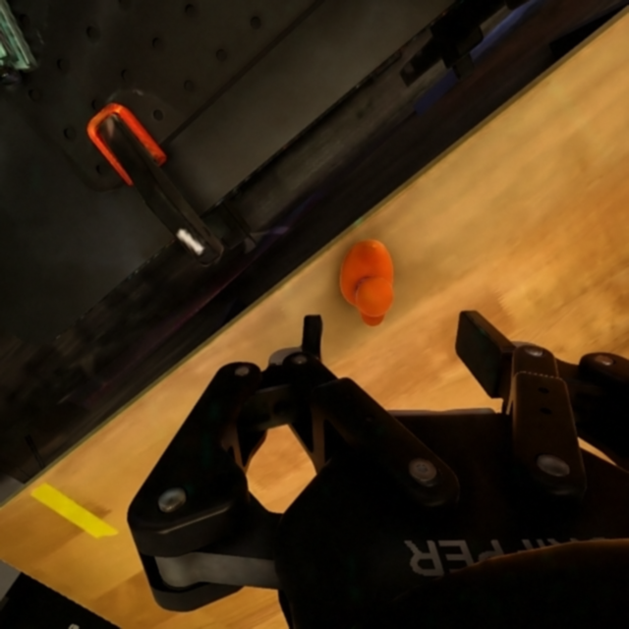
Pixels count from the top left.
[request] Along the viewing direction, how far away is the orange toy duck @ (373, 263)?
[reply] 0.232 m.
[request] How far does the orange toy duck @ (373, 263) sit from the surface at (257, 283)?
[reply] 0.824 m.
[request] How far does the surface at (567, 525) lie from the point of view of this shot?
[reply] 0.065 m.
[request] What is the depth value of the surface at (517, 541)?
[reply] 0.063 m.
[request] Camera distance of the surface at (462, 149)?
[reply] 0.230 m.
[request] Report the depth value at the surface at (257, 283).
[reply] 1.029 m.
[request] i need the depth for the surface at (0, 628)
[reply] 1.281 m.
